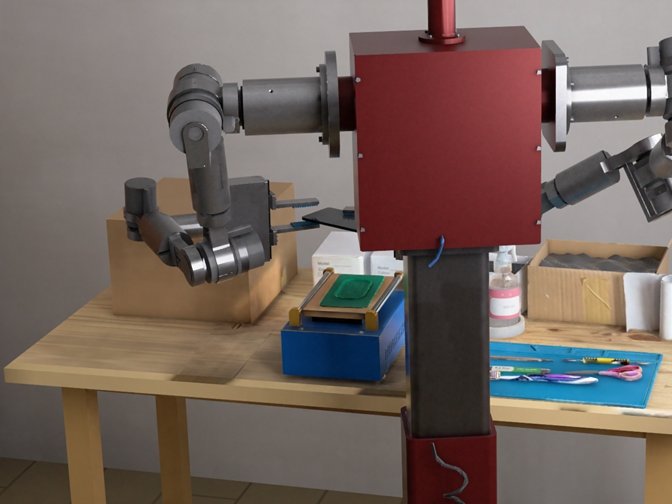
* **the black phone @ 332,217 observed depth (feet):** 9.9
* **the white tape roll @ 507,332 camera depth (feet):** 10.2
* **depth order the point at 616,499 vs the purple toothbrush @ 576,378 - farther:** point at 616,499
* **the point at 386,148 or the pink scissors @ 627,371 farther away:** pink scissors @ 627,371
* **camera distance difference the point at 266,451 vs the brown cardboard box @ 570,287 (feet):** 4.3
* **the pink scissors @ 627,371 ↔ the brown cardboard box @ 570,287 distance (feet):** 0.9
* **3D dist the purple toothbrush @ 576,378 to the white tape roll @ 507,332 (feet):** 0.8
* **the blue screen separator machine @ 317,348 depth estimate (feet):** 9.6
